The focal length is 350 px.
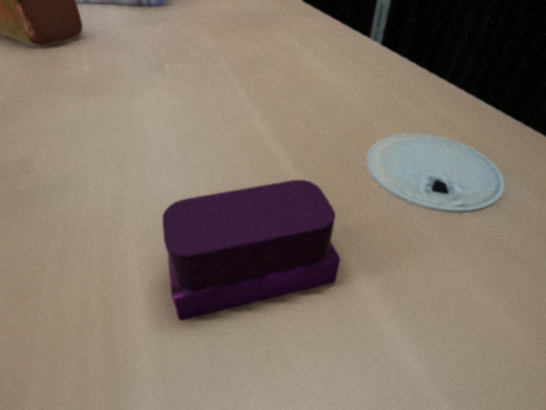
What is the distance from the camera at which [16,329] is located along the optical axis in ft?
0.42

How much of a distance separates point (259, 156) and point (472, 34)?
682 millimetres

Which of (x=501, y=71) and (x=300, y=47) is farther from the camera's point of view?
(x=501, y=71)

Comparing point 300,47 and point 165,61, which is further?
point 300,47

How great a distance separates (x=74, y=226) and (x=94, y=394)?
3.31 inches

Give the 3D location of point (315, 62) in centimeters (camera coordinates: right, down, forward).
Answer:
(4.1, -13.8, 33.7)

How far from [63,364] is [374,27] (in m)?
0.99

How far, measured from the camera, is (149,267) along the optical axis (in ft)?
0.49

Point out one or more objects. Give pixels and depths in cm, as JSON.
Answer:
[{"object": "pale blue disc", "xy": [419, 166], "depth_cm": 20.4}, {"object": "purple block", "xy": [290, 224], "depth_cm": 12.2}]

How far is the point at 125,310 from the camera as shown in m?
0.13

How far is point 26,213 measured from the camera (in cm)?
17.3

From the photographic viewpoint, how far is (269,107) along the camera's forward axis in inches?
10.38

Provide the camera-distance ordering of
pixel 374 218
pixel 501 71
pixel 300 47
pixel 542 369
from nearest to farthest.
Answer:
pixel 542 369
pixel 374 218
pixel 300 47
pixel 501 71

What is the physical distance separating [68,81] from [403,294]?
0.31 m

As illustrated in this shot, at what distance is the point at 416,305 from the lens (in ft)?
0.45

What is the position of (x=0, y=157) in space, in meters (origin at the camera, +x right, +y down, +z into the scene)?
(-0.164, -0.029, 0.209)

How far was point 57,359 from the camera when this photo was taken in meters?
0.12

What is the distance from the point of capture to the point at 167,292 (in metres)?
0.14
